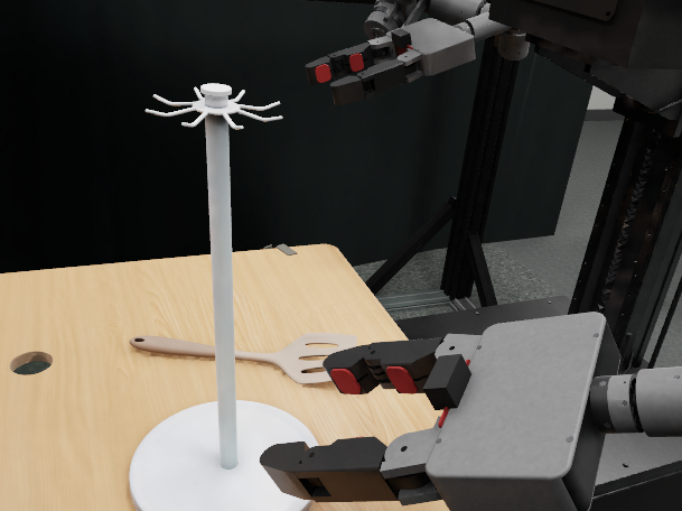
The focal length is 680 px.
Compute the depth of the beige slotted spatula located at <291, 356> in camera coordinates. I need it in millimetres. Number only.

929

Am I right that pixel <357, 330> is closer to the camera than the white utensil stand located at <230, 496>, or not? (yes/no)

No.

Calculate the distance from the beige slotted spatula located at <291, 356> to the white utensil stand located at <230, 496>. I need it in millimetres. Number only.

248

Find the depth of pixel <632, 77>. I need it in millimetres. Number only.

938

